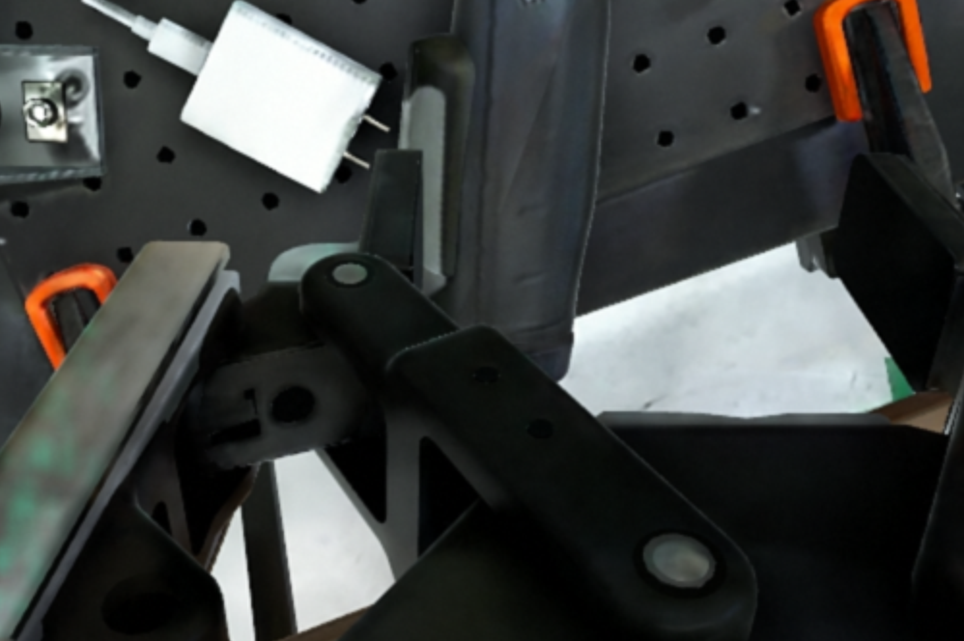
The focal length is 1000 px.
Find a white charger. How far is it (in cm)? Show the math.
Pixel: (306, 139)
Opposite edges: (200, 128), (263, 11)
Size in pixels = √((263 − 200)² + (128 − 11)²) = 133 px
Physical size ≈ 3.9 cm
Depth = focal length × physical size ÷ size in pixels = 1000 × 3.9 ÷ 133 = 29.3 cm
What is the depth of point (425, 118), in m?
0.279
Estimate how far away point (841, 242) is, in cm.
16.6
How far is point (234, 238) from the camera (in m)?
0.326
